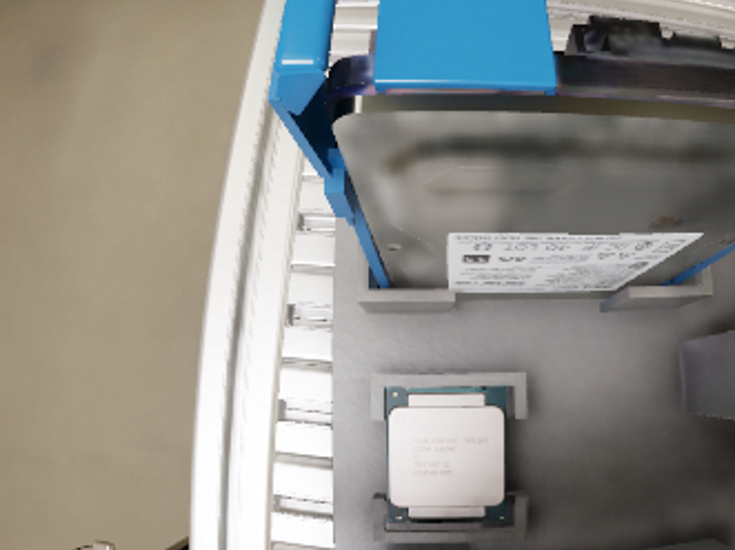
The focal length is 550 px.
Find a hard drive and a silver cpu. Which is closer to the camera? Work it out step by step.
Hard drive: at (467, 89), depth ≈ 7.8 cm
Silver cpu: at (438, 446), depth ≈ 19.2 cm
Compare the depths: 7.8 < 19.2
Closer to the camera: hard drive
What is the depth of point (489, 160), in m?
0.086
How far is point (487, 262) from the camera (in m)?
0.148
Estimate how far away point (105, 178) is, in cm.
115.5
